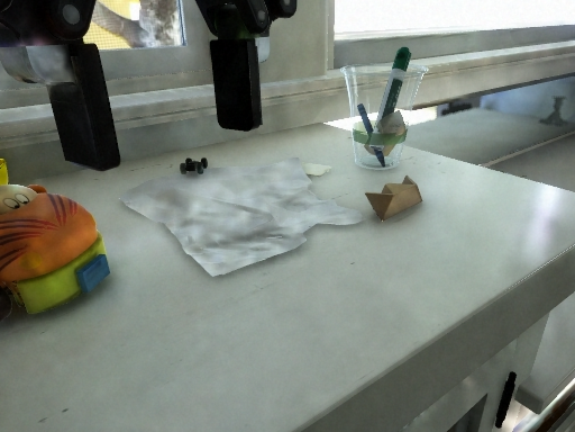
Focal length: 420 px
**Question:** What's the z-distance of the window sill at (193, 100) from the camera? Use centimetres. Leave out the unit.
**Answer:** 53.4

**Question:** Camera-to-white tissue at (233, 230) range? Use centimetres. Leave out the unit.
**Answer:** 34.5

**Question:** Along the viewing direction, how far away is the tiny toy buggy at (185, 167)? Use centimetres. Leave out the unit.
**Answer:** 48.2

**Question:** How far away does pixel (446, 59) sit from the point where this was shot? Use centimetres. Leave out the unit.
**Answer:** 86.4

